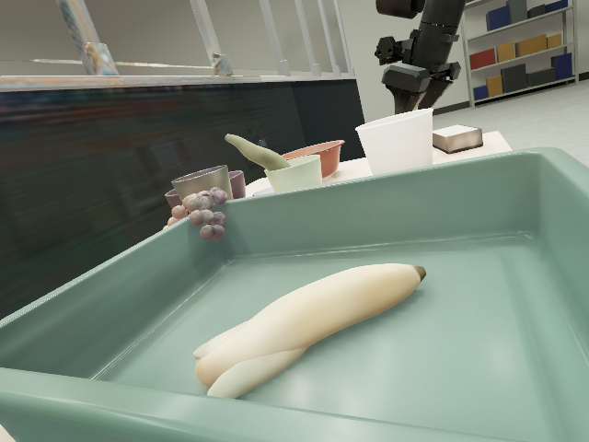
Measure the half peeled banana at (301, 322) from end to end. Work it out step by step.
Physical size: about 14.4 cm
Edge pixels: (200, 382), (400, 264)
Apparent size = sqrt((400 - 200)^2 + (382 - 264)^2) = 232 px
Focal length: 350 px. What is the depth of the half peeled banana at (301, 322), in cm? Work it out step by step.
Distance = focal length * physical size / apparent size = 350 * 14.4 / 232 = 21.7 cm
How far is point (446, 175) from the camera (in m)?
0.293
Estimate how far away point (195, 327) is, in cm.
28.2
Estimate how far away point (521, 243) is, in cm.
27.2
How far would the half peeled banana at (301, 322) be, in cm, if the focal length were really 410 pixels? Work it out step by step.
Distance = focal length * physical size / apparent size = 410 * 14.4 / 232 = 25.4 cm
